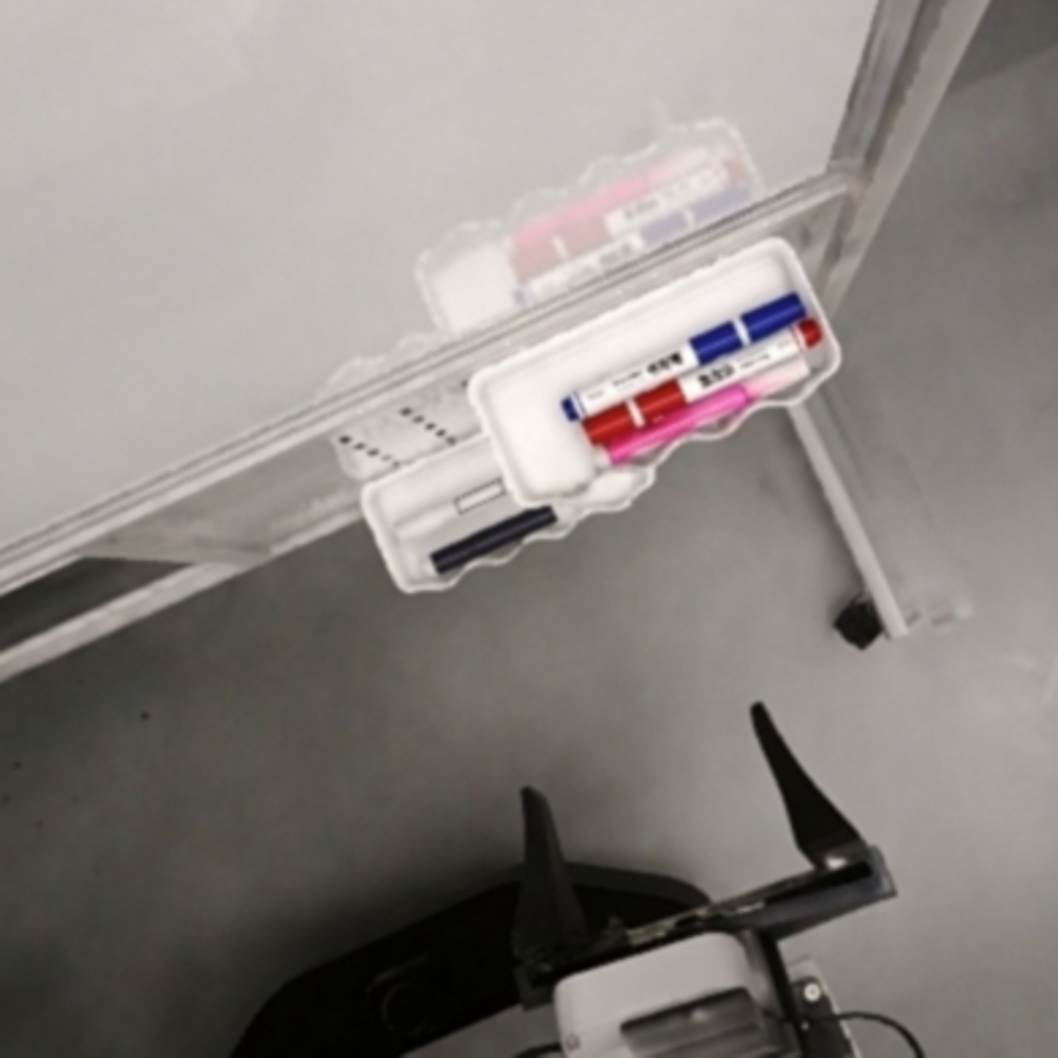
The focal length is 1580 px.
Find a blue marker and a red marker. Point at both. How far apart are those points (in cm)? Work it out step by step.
Blue marker: pixel (651, 368), depth ≈ 88.7 cm
Red marker: pixel (803, 333), depth ≈ 87.9 cm
Offset across the image ≈ 8.6 cm
Depth offset = 88.7 − 87.9 = 0.8 cm
Straight-line distance = √(offset across the image² + depth offset²) = √(8.6² + 0.8²) = 8.6 cm
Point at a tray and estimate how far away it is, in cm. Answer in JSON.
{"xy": [414, 482], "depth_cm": 113.1}
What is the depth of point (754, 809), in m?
1.509
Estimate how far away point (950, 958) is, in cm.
147.6
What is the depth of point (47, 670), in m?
1.606
